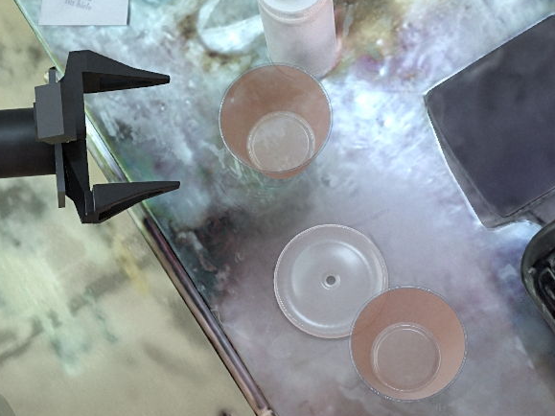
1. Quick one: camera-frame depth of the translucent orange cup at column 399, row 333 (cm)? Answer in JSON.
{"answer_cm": 153}
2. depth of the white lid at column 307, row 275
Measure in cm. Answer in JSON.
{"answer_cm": 153}
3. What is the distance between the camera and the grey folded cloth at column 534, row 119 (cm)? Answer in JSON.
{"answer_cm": 155}
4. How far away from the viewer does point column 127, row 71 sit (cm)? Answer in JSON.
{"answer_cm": 148}
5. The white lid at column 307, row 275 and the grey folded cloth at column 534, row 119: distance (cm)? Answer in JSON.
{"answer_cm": 24}
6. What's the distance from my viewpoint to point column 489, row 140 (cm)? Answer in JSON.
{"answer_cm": 154}
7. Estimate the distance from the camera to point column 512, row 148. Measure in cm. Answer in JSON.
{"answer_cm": 154}
